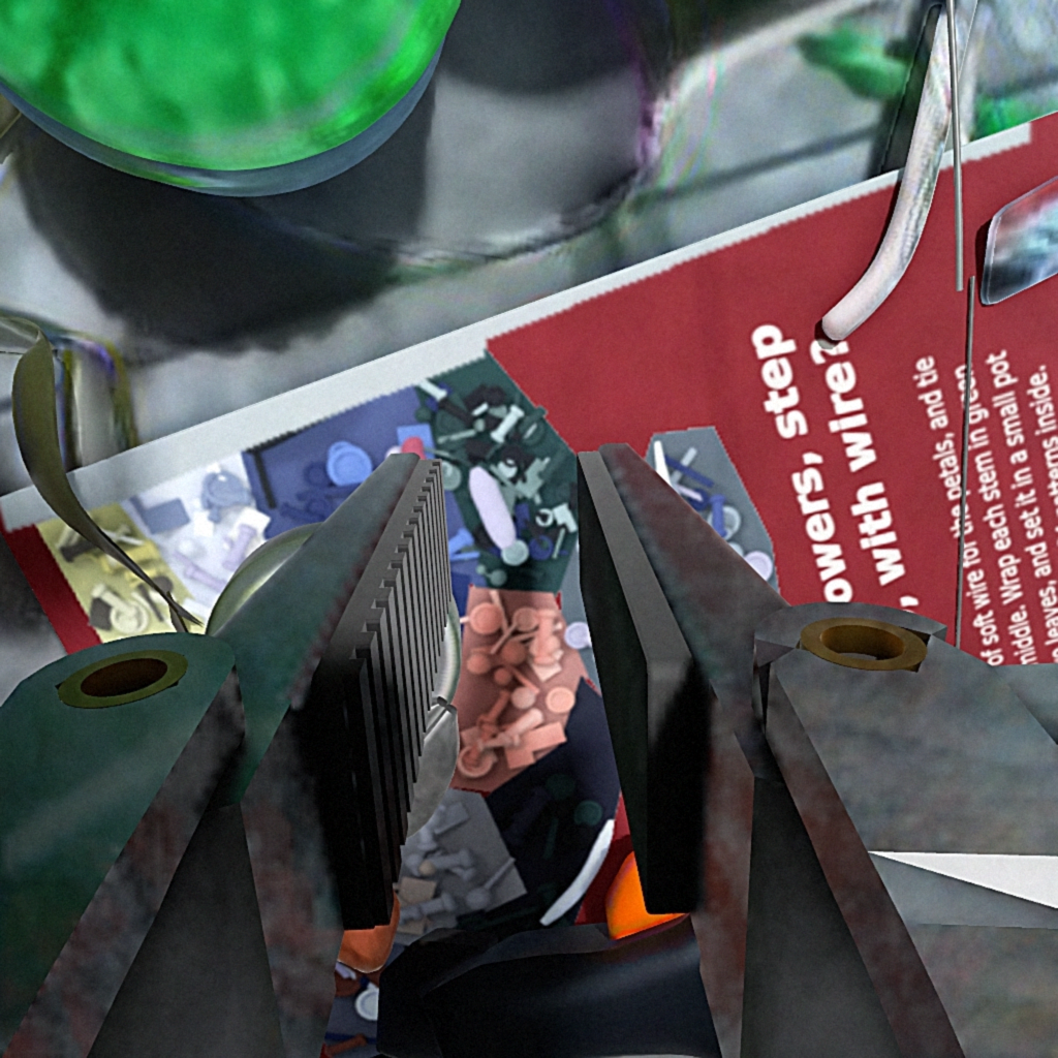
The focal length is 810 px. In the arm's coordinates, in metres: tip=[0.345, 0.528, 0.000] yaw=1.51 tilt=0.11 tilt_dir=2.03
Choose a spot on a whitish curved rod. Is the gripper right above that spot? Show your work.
Whitish curved rod: pixel (906, 225)
Going straight down, the gripper lands at: (488, 456)
Offset right in the image ≈ 0.084 m
Offset up in the image ≈ 0.041 m
Image right, in the arm's axes = (cos(yaw), sin(yaw)) = (cos(1.51), sin(1.51)) = (0.061, 0.998)
Image up, in the arm's axes = (-sin(yaw), cos(yaw)) = (-0.998, 0.061)
Move = offset right · image right + offset up · image up = 0.084 · (0.061, 0.998) + 0.041 · (-0.998, 0.061) = (-0.036, 0.086) m
Goal = tip + move = (0.345, 0.528) + (-0.036, 0.086) = (0.309, 0.614) m
Distance to move = √((-0.036)² + 0.086²) = 0.093 m
Lined up (within 0.02 m)? 0.093 ≥ 0.02, so no
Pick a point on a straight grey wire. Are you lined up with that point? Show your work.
Straight grey wire: pixel (970, 302)
Going straight down, the gripper lands at: (488, 456)
Offset right in the image ≈ 0.103 m
Offset up in the image ≈ 0.026 m
Image right, in the arm's axes = (cos(yaw), sin(yaw)) = (cos(1.51), sin(1.51)) = (0.061, 0.998)
Image up, in the arm's axes = (-sin(yaw), cos(yaw)) = (-0.998, 0.061)
Move = offset right · image right + offset up · image up = 0.103 · (0.061, 0.998) + 0.026 · (-0.998, 0.061) = (-0.020, 0.104) m
Goal = tip + move = (0.345, 0.528) + (-0.020, 0.104) = (0.325, 0.632) m
Distance to move = √((-0.020)² + 0.104²) = 0.106 m
Lined up (within 0.02 m)? 0.106 ≥ 0.02, so no
